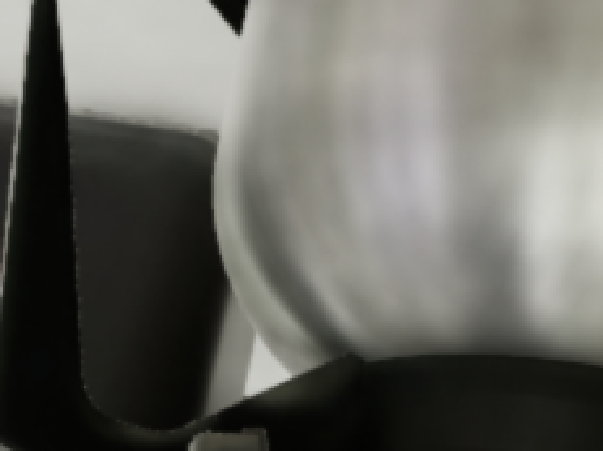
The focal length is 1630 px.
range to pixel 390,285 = 0.288 m.
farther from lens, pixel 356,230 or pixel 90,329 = Pixel 90,329.
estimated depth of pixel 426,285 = 0.284 m.
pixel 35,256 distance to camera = 0.300 m.
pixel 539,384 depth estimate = 0.282 m.
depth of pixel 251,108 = 0.313 m.
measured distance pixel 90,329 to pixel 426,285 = 0.234 m.
